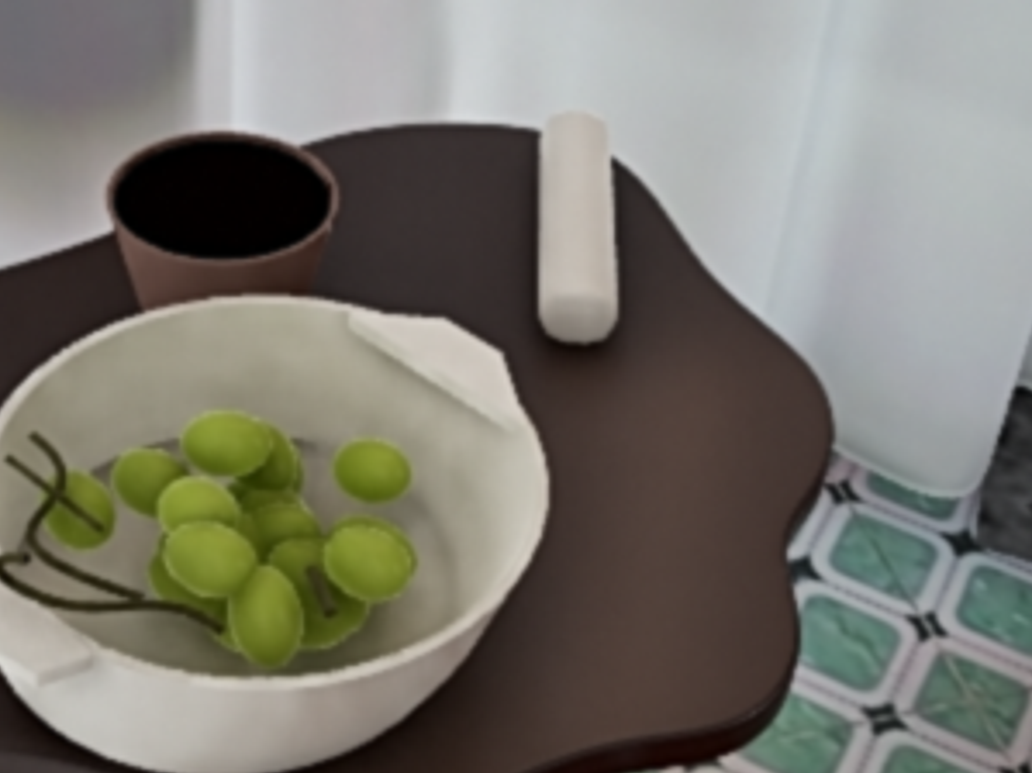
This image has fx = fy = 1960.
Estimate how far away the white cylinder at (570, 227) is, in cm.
78.4
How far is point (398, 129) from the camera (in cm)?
87.4
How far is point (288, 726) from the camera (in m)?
0.55
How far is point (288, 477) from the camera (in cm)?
62.8
